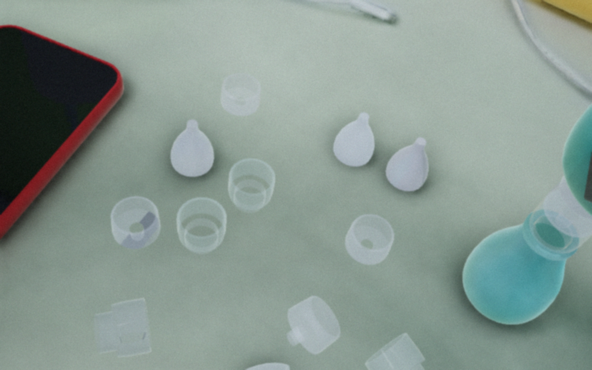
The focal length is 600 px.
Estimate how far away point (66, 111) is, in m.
0.28
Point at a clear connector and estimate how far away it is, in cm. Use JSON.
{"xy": [114, 332], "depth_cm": 21.2}
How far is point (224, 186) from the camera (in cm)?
27.6
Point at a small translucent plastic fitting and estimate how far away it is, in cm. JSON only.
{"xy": [381, 231], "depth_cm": 27.3}
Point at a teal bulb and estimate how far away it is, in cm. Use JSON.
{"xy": [499, 289], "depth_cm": 23.5}
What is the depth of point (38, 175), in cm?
25.4
